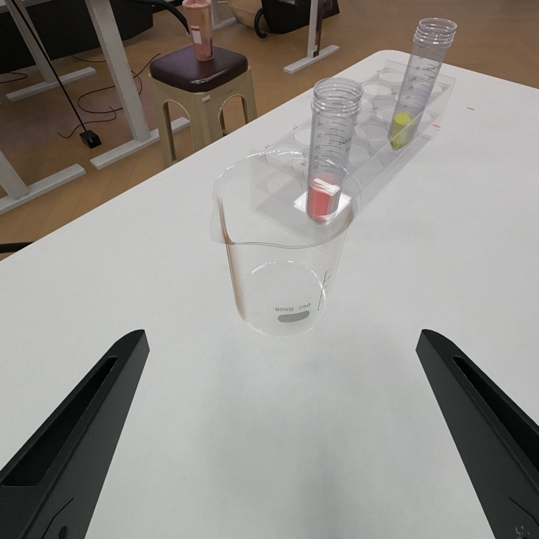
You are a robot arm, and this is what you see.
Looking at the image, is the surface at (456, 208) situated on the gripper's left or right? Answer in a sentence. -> To bring the tool in line with the surface at (456, 208), nudge it right.
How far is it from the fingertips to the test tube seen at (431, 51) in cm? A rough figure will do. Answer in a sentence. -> From the end effector fingertips to the test tube seen at (431, 51) it is 29 centimeters.
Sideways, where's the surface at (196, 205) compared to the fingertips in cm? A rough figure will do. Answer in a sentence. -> With respect to the gripper tips, the lateral displacement of the surface at (196, 205) is 7 centimeters to the left.
